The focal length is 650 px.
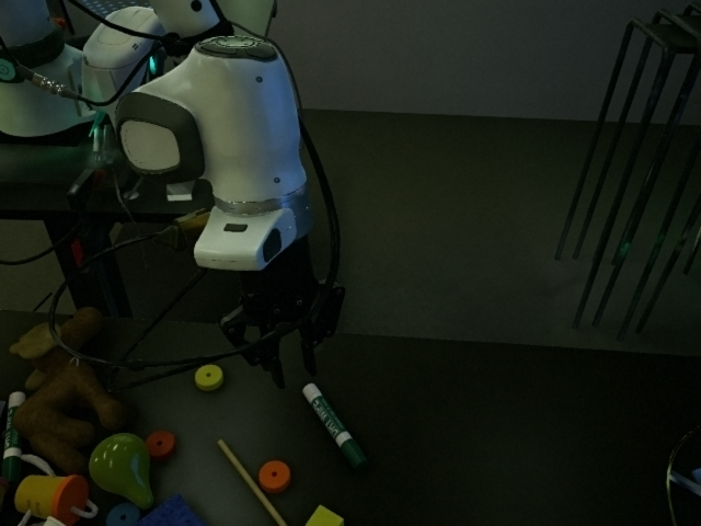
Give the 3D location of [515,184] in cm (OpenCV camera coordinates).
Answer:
(61.7, -29.3, 244.3)

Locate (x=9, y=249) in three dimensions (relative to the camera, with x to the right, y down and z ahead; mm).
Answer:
(-1112, -45, 2127)

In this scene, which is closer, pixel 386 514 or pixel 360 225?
pixel 386 514

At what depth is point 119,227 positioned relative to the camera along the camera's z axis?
7.285 feet

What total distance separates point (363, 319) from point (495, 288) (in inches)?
17.04

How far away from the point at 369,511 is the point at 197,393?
0.842ft

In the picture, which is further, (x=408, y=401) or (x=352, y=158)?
(x=352, y=158)

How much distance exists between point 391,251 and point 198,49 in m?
1.627

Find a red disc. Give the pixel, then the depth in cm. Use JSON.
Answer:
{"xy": [161, 439], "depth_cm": 73.8}

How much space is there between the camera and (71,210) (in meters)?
0.959

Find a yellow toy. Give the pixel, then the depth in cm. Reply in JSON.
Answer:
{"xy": [36, 490], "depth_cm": 65.6}

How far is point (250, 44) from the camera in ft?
1.815

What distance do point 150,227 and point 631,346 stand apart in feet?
4.632

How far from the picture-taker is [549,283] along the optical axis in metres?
2.036

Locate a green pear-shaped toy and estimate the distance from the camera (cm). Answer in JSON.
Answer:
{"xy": [122, 473], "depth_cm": 66.8}

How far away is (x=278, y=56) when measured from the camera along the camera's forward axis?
559mm

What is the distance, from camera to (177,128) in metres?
0.560

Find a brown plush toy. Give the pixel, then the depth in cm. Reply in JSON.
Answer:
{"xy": [53, 436], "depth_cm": 73.2}

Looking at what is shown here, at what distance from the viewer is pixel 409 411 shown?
0.785 metres

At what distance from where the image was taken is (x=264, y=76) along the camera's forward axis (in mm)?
539

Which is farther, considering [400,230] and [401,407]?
[400,230]
